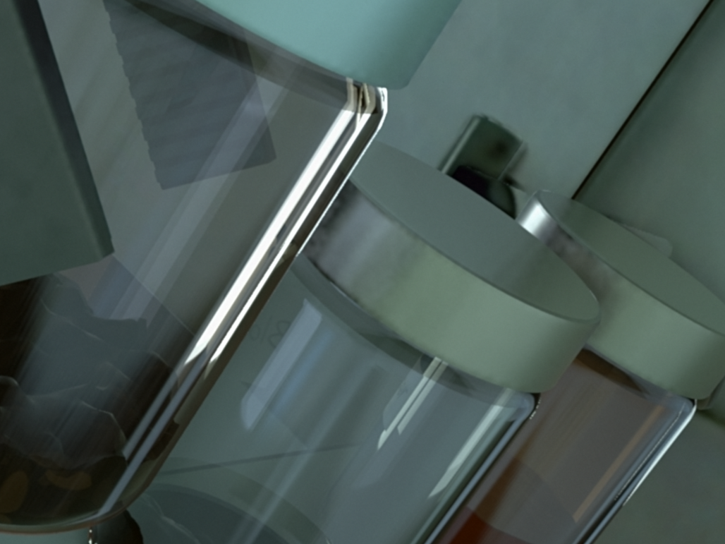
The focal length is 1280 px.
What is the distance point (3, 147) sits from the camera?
0.164 meters

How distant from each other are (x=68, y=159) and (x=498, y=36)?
12.34 inches

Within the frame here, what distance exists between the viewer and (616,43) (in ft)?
1.424

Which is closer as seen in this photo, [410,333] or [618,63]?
[410,333]

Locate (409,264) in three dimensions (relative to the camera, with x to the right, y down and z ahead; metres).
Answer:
(0.009, -0.001, 0.253)

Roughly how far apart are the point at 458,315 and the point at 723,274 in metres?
0.190

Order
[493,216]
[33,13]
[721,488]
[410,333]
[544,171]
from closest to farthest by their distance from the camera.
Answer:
1. [33,13]
2. [410,333]
3. [493,216]
4. [721,488]
5. [544,171]

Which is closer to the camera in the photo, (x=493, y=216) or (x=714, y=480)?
(x=493, y=216)

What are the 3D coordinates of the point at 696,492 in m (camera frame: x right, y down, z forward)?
(0.109, 0.072, 0.418)

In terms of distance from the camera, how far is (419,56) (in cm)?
19.5

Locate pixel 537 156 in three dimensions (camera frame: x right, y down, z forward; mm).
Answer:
(61, -40, 447)

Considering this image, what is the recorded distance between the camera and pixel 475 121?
460 mm

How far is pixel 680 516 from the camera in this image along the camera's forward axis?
420 mm

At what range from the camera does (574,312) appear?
0.271m

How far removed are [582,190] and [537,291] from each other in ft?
0.594

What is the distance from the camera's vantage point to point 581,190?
0.442m

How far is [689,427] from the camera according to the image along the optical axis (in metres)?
0.420

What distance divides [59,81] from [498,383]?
0.127 meters

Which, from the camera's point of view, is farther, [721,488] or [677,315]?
[721,488]

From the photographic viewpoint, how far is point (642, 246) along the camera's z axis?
0.376 meters

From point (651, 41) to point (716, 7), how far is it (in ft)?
0.077

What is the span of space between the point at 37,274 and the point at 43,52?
2.9cm

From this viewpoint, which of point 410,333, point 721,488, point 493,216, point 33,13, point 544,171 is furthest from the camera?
point 544,171
